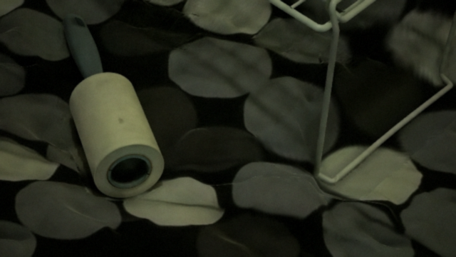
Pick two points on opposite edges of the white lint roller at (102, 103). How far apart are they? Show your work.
Physical size: about 6.0 cm
Edges: (72, 114), (135, 93)
Size in the image = sqrt((135 - 72)^2 + (114 - 93)^2) = 66 px
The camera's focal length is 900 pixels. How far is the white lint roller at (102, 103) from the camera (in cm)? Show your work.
Distance from the camera = focal length * physical size / size in the image = 900 * 6.0 / 66 = 81.8 cm
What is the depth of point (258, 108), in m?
0.844
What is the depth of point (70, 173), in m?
0.777
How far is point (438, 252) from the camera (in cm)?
77.9
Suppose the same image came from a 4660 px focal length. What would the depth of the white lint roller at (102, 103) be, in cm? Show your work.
Distance from the camera = focal length * physical size / size in the image = 4660 * 6.0 / 66 = 423.6 cm
